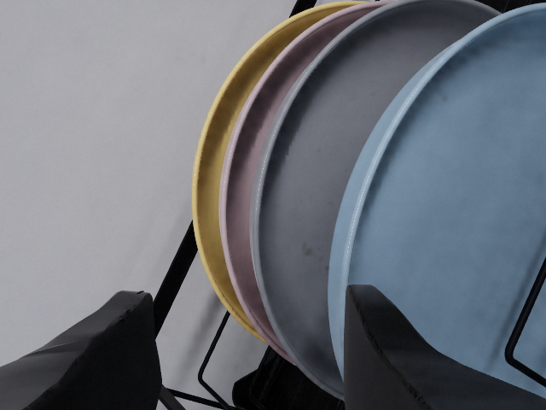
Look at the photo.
**Question:** Need to know if the spot at pixel [534, 26] is further from the camera than the spot at pixel [244, 207]. Format: JSON
**Answer:** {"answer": false}

**Question:** So how far is the spot at pixel [244, 207] from the spot at pixel [124, 172], in inches? Format: JSON
**Answer:** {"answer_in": 7.9}

**Question:** Give the 3D distance separating the spot at pixel [534, 26] and the spot at pixel [444, 247]. Use inches. Format: JSON
**Answer:** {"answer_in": 3.4}

**Question:** Where along the depth axis is the spot at pixel [444, 247], counting from the camera, in inches? Format: JSON
**Answer:** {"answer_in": 9.3}

**Question:** From the camera's viewpoint, is the spot at pixel [461, 160] closer in than the spot at pixel [124, 172]? Format: JSON
**Answer:** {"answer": true}

**Question:** What's the depth to the spot at pixel [264, 164], in inches? Format: JSON
**Answer:** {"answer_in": 9.4}

